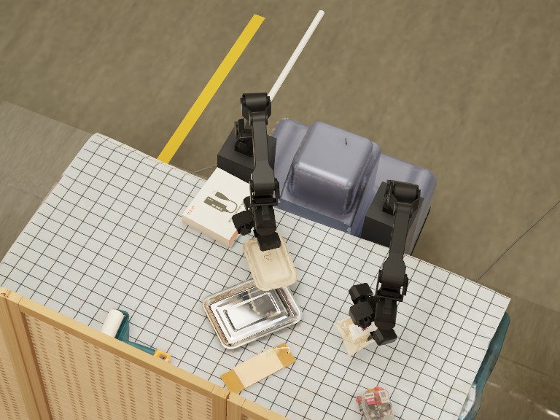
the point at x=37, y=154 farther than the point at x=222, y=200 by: 99 cm.
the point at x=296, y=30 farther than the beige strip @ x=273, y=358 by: 161 cm.
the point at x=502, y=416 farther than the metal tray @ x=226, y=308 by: 67 cm.
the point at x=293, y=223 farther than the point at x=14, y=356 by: 103 cm.
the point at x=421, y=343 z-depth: 349 cm.
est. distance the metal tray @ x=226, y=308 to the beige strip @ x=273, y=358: 20 cm.
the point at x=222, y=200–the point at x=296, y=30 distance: 158 cm.
